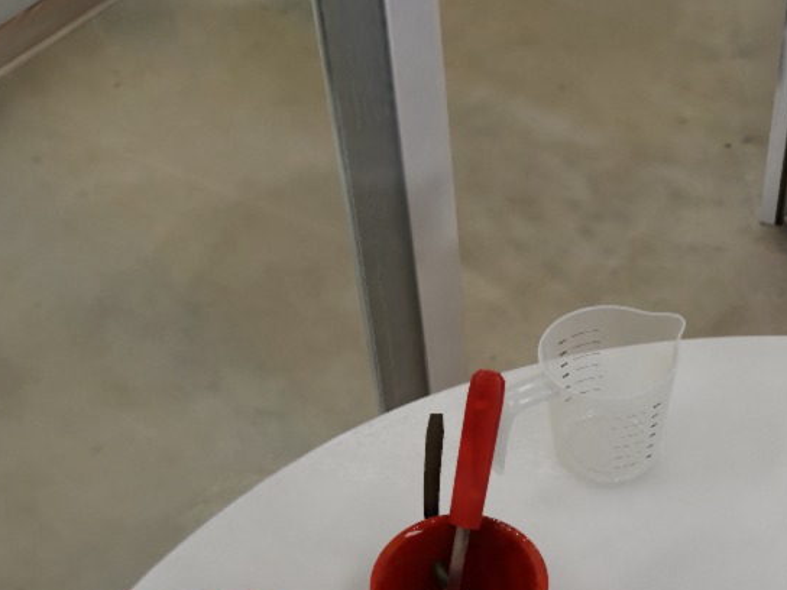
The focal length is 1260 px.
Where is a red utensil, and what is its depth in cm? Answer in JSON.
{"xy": [483, 409], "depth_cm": 65.0}
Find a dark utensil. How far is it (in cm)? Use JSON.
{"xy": [434, 469], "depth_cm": 68.9}
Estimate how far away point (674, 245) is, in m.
2.054
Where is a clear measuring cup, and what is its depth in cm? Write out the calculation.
Location: (580, 353)
Opposite edges: (574, 475), (604, 305)
Size in the image = √((604 − 574)² + (475 − 305)²) = 173 px
Physical size ≈ 10.7 cm
Distance from the camera = focal length × physical size ÷ size in the image = 1260 × 10.7 ÷ 173 = 77.9 cm
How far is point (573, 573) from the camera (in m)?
0.743
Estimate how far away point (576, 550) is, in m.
0.755
